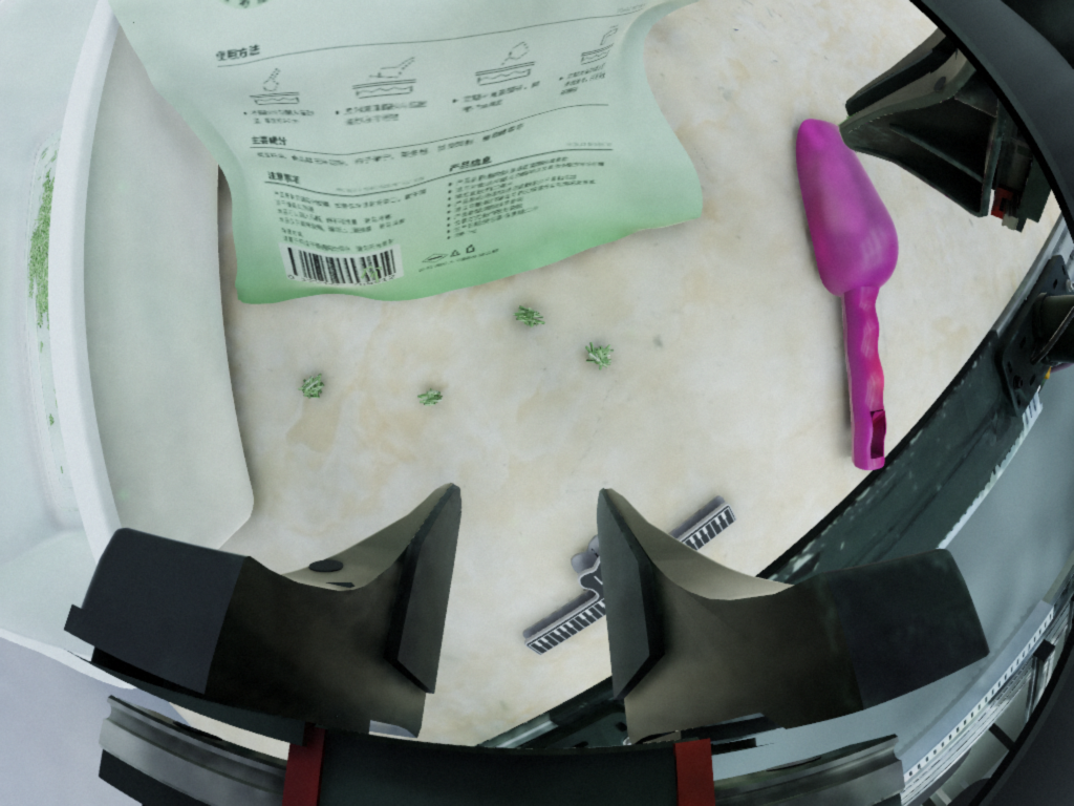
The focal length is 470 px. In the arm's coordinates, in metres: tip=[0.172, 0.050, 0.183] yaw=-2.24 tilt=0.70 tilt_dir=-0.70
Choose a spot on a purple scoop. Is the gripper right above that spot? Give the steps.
Purple scoop: pixel (846, 203)
Spot straight below the gripper: (525, 424)
Offset right in the image ~ 0.182 m
Offset up in the image ~ 0.135 m
Image right, in the arm's axes = (cos(yaw), sin(yaw)) = (cos(-2.24), sin(-2.24)) = (-0.620, -0.784)
Image up, in the arm's axes = (-sin(yaw), cos(yaw)) = (0.784, -0.620)
Move = offset right * image right + offset up * image up = 0.182 * (-0.620, -0.784) + 0.135 * (0.784, -0.620) = (-0.007, -0.226) m
New position = tip + move = (0.172, 0.050) + (-0.007, -0.226) = (0.165, -0.176) m
Length of the move = sqrt((-0.007)**2 + (-0.226)**2) = 0.226 m
Lined up (within 0.02 m)? 0.226 >= 0.02, so no
